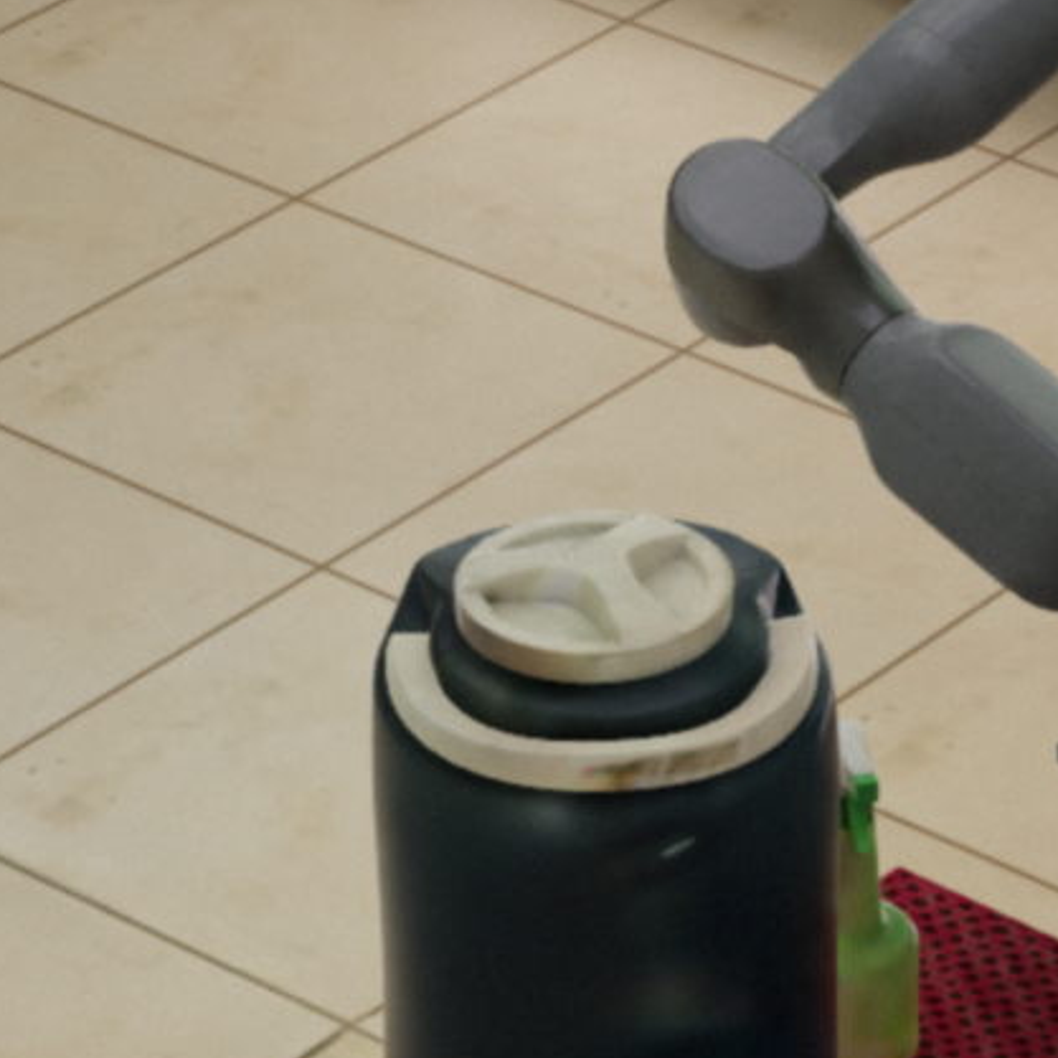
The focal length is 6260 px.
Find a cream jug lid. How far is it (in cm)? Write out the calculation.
Position in the image: (600, 615)
Edges: (454, 596), (733, 596)
Span in pixels = 733 - 454 = 279 px
Actual span ≈ 14.4 cm
Depth = focal length · actual span / span in pixels = 6260 · 14.4 / 279 = 323.1 cm
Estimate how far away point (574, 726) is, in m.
3.20
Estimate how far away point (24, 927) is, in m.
5.12
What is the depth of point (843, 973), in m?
3.59
